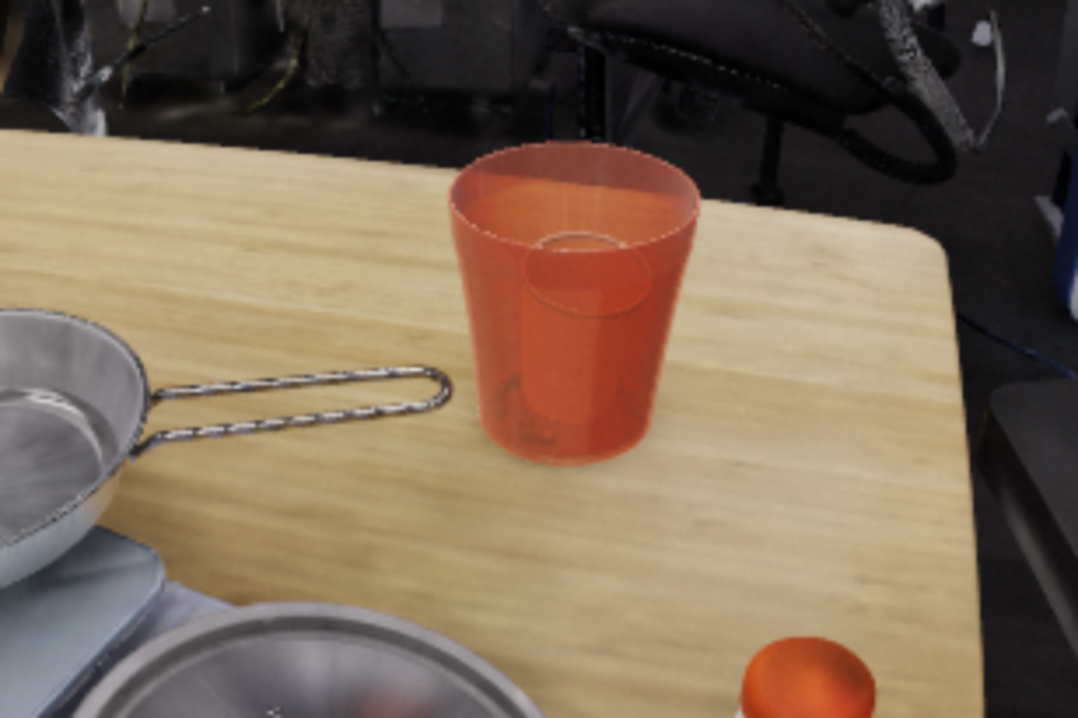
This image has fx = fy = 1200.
**The large red cup seen at 544,387 width? Roughly is fine. Don't use digits.**
six centimetres

**camera to the large red cup seen at 544,387 distance pls
Roughly is fine. Don't use digits.**
thirty-six centimetres

**Distance from the office chair seen at 754,61 to the white shaker seen at 810,691? Roughly is fine. Don't use digits.**
one hundred twenty-eight centimetres

**What size is the large red cup seen at 544,387 along its longest edge? Roughly is fine. Don't use digits.**
ten centimetres

**Checking: how far is the white shaker from my camera right now? Roughly is fine. Don't use digits.**
twenty-three centimetres

